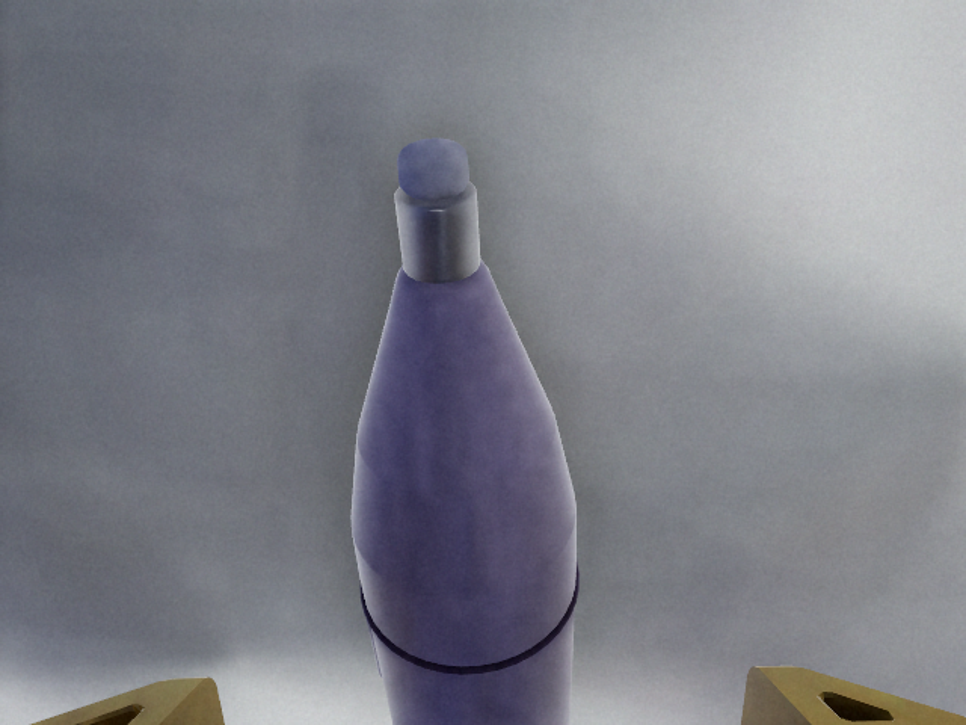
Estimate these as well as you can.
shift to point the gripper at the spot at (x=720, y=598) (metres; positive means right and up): (+0.032, +0.007)
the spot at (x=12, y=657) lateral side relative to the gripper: left
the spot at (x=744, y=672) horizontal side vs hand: right
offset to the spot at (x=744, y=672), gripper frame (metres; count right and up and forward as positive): (+0.039, -0.010, +0.015)
